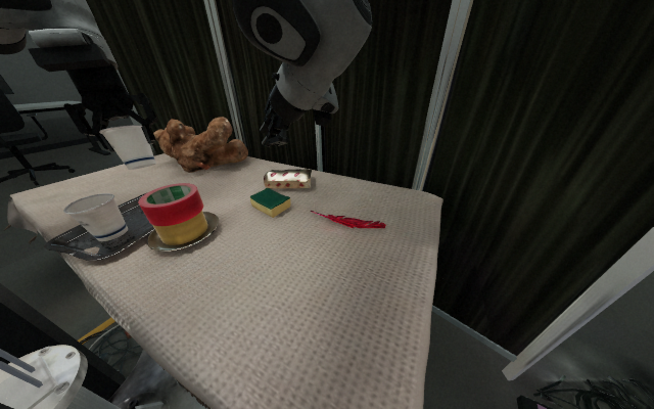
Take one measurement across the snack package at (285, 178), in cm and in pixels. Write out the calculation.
Actual span ≈ 14.6 cm
Edges: (263, 178), (310, 178)
Apparent span = 310 − 263 = 47 px
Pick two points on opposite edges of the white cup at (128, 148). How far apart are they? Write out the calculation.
Actual span ≈ 10.0 cm
Edges: (119, 126), (138, 168)
Apparent span = √((138 − 119)² + (168 − 126)²) = 46 px
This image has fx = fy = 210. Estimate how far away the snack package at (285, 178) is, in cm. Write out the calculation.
Distance = focal length × actual span / apparent span = 210 × 14.6 / 47 = 65.2 cm
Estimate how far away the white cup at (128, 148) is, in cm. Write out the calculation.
Distance = focal length × actual span / apparent span = 210 × 10.0 / 46 = 45.7 cm
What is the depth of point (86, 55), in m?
0.368
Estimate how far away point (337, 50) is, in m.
0.292
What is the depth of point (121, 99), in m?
0.443
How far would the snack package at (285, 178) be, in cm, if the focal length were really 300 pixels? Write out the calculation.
Distance = focal length × actual span / apparent span = 300 × 14.6 / 47 = 93.2 cm
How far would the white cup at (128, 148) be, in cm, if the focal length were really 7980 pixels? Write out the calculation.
Distance = focal length × actual span / apparent span = 7980 × 10.0 / 46 = 1734.8 cm
